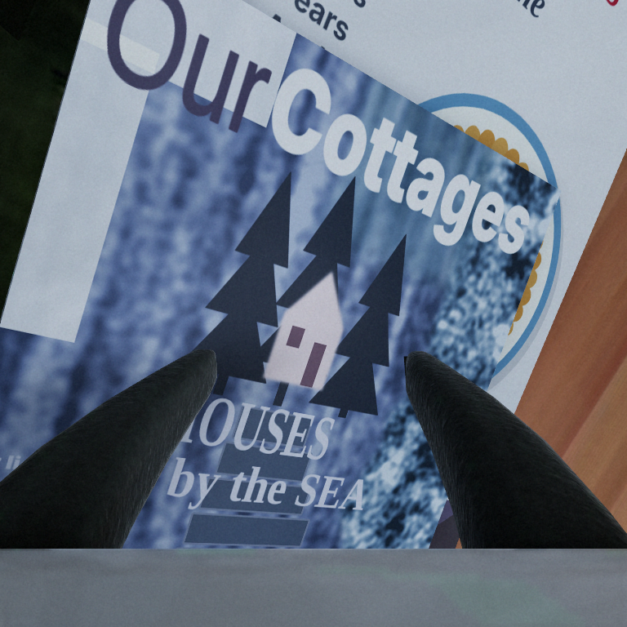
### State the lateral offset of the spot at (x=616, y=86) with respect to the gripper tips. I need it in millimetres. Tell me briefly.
145 millimetres right, approximately.

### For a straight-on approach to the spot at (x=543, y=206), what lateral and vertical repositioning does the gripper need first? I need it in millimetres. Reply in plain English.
107 millimetres right and 27 millimetres up in the gripper's own frame.

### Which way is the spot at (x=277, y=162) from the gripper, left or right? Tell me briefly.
Left, no doubt.

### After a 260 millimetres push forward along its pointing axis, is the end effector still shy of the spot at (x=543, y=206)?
No.

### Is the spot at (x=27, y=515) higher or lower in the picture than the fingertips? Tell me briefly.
In the picture, the spot at (x=27, y=515) appears lower than the fingertips.

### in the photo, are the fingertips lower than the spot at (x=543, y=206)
Yes.

